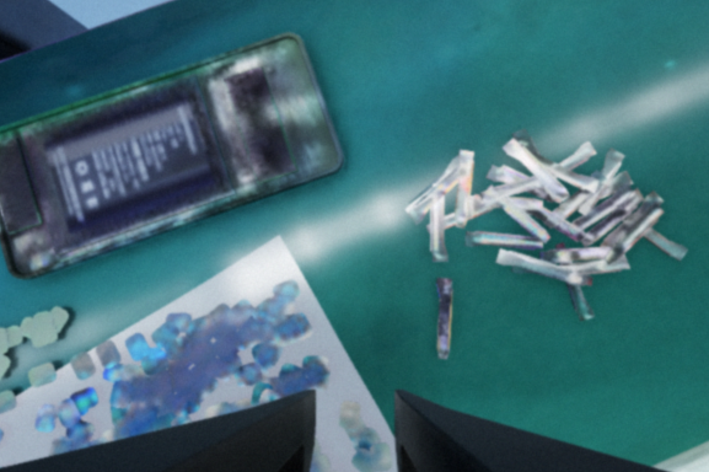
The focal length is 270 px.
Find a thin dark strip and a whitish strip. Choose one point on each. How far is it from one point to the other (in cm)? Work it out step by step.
Thin dark strip: pixel (445, 282), depth: about 12.9 cm
Whitish strip: pixel (495, 171), depth: about 13.2 cm
Gap in the image plane: about 5.9 cm
Depth gap = 13.2 - 12.9 = 0.3 cm
Total distance = sqrt(gap in the image plane^2 + depth gap^2) = sqrt(5.9^2 + 0.3^2) = 5.9 cm
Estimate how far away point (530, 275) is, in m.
0.13
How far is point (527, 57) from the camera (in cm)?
13.8
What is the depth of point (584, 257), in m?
0.13
